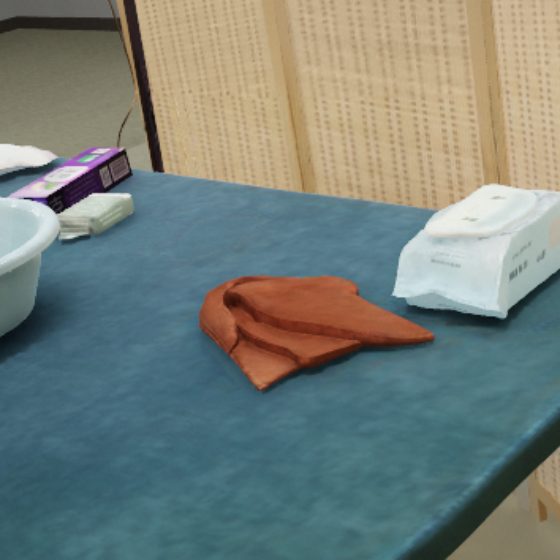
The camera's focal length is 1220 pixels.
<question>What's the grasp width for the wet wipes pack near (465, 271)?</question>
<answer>10.7 centimetres</answer>
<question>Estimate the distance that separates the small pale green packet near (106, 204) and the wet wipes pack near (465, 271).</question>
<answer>51.9 centimetres</answer>
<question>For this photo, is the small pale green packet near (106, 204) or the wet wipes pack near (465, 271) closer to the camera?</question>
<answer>The wet wipes pack</answer>
